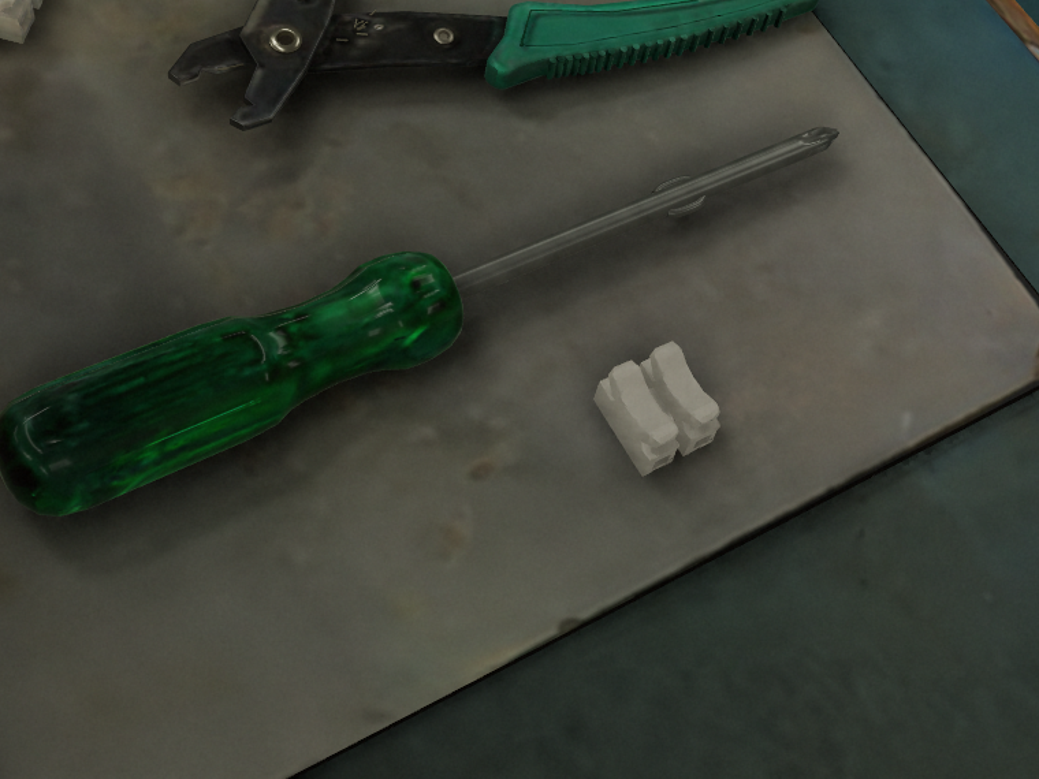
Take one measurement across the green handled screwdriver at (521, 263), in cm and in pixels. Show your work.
Real size ~ 18.4 cm
Edge pixels: (0, 472), (835, 138)
Size in pixels = sqrt((835 - 0)**2 + (472 - 138)**2) = 899 px
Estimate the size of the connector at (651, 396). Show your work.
Real size ~ 2.2 cm
Edge pixels: (629, 360), (687, 453)
Size in pixels = sqrt((687 - 629)**2 + (453 - 360)**2) = 110 px
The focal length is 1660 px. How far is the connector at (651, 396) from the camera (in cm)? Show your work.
Depth = focal length * real size / size in pixels = 1660 * 2.2 / 110 = 33.2 cm
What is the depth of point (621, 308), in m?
0.346
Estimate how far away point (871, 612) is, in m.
0.325
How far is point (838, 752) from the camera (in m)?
0.311
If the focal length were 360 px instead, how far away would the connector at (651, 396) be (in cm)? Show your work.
Depth = focal length * real size / size in pixels = 360 * 2.2 / 110 = 7.2 cm
